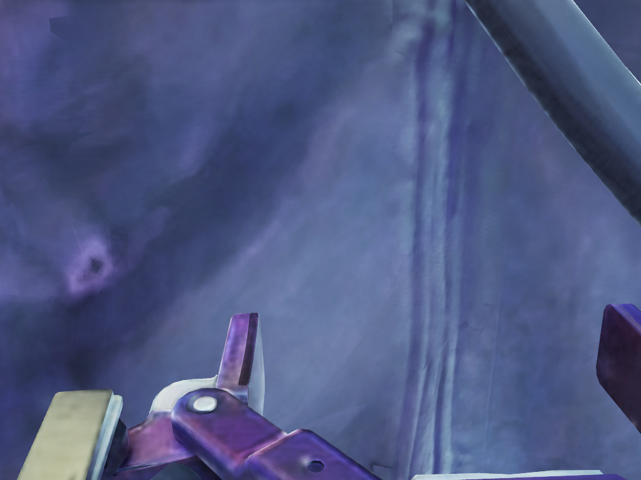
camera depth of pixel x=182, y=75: 22 centimeters
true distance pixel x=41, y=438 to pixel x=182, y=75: 14 centimeters
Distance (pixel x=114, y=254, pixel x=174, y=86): 7 centimeters
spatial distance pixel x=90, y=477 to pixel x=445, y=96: 18 centimeters
